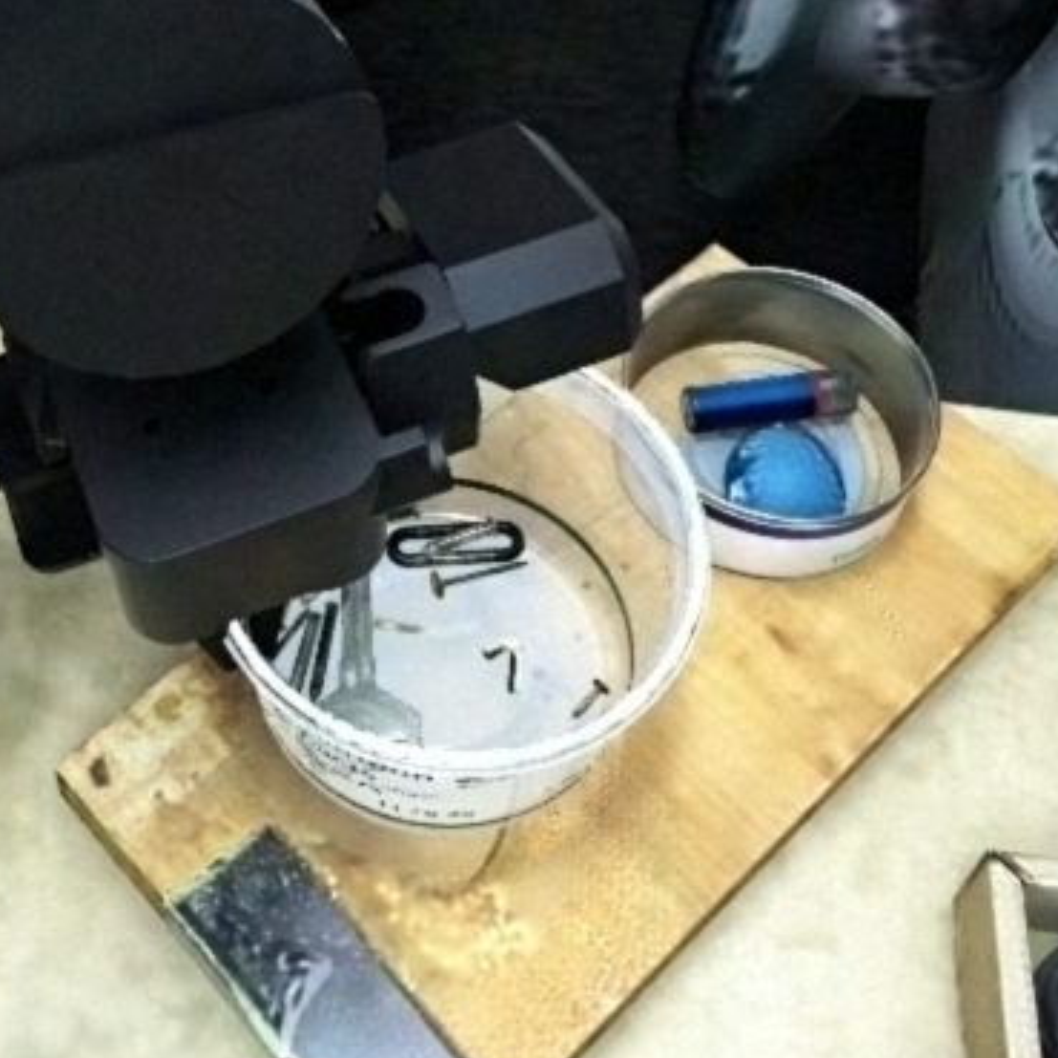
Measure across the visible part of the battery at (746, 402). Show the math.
Actual span ≈ 5.1 cm
Opposite edges: (682, 411), (857, 389)
Span in pixels = sqrt((857 - 682)^2 + (411 - 389)^2) = 176 px
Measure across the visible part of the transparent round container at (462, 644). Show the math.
Actual span ≈ 11.7 cm
Opposite edges: (318, 789), (670, 437)
Span in pixels = sqrt((670 - 318)^2 + (789 - 437)^2) = 498 px
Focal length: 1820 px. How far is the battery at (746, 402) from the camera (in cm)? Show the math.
Depth = focal length * actual span / span in pixels = 1820 * 5.1 / 176 = 52.7 cm
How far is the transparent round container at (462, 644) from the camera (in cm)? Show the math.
Depth = focal length * actual span / span in pixels = 1820 * 11.7 / 498 = 42.8 cm
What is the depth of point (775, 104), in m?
1.234
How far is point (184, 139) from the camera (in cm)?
22.7
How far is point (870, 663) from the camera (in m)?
0.484
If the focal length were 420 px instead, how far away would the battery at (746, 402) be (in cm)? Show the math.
Depth = focal length * actual span / span in pixels = 420 * 5.1 / 176 = 12.2 cm
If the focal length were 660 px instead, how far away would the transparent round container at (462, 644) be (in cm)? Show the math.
Depth = focal length * actual span / span in pixels = 660 * 11.7 / 498 = 15.5 cm
